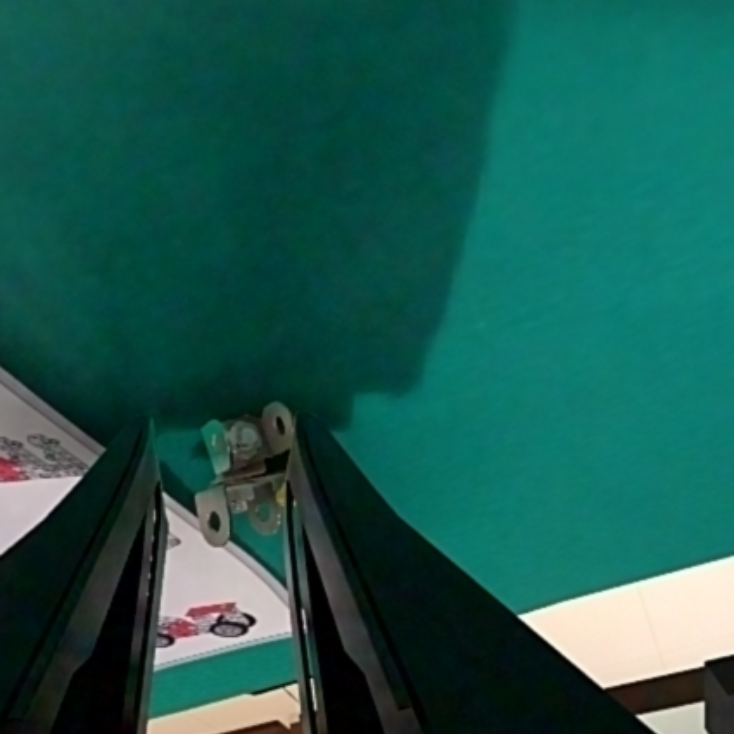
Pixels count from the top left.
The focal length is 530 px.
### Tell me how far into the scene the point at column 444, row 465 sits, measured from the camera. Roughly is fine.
13 cm

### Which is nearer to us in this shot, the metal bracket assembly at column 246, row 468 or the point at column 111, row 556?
The point at column 111, row 556

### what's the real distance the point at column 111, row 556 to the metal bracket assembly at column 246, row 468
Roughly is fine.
4 cm

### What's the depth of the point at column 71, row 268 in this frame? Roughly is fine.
8 cm

